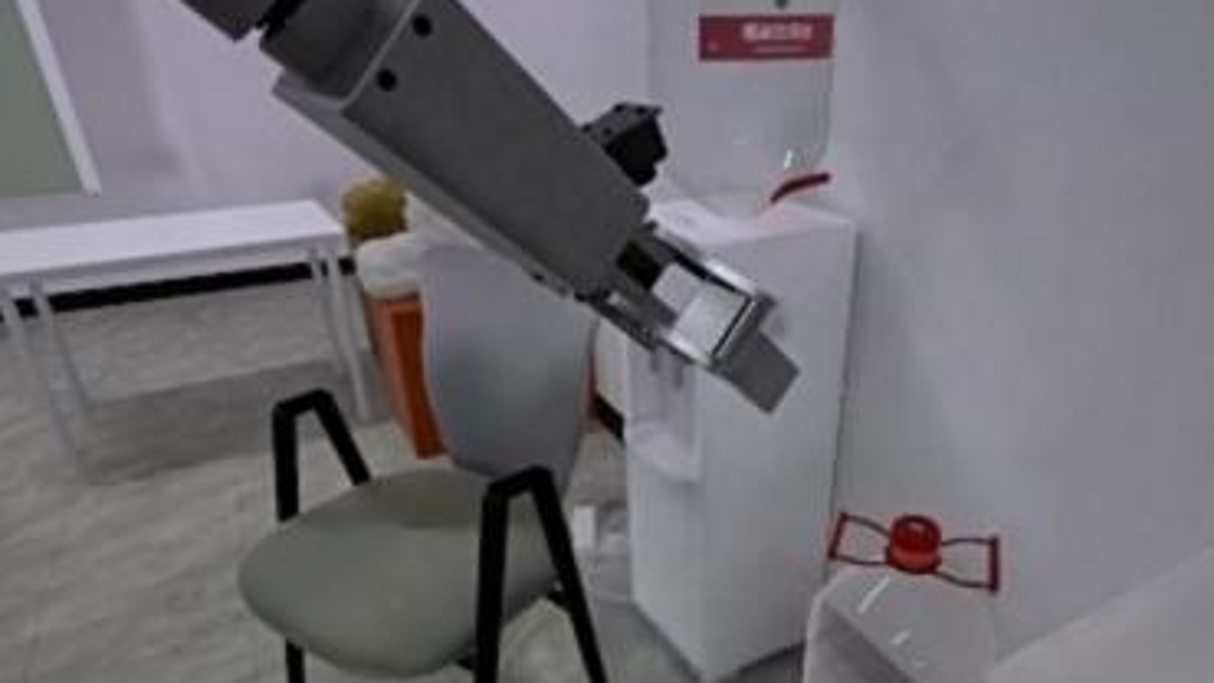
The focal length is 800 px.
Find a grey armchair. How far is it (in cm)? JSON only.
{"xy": [523, 366], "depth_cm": 127.0}
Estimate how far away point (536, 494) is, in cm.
99.6
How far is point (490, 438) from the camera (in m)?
1.333
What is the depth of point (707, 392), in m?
1.233
